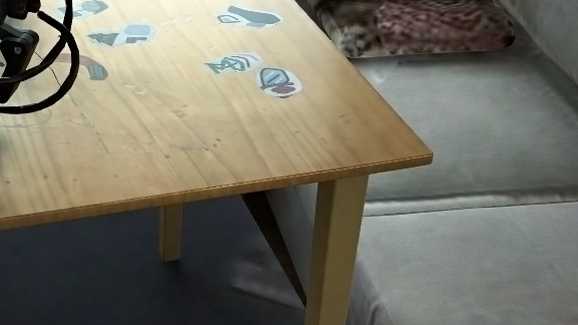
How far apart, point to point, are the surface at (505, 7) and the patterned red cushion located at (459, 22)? 0.9 ft
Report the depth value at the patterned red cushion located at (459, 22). 7.6 ft
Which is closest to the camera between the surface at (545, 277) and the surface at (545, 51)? The surface at (545, 277)
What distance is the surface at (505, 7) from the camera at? 8.4 ft
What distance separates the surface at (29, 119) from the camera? 3.3 ft
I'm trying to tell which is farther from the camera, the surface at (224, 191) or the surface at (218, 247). The surface at (218, 247)
